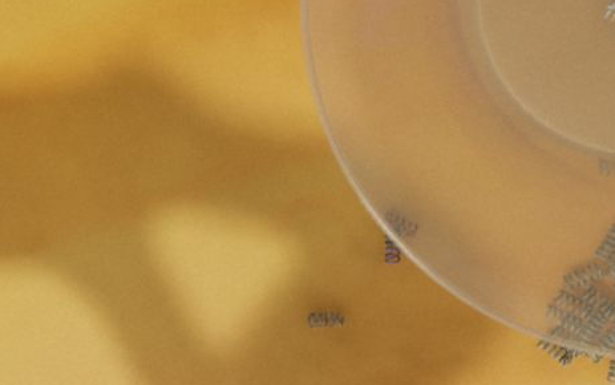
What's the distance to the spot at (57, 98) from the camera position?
270 mm.
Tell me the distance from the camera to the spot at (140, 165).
268 mm.
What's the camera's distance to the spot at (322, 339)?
268 mm.
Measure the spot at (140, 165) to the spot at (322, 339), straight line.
85 mm.
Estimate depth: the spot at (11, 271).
302 mm.
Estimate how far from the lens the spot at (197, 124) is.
256 mm.
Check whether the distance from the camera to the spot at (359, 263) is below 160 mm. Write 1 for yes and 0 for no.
0
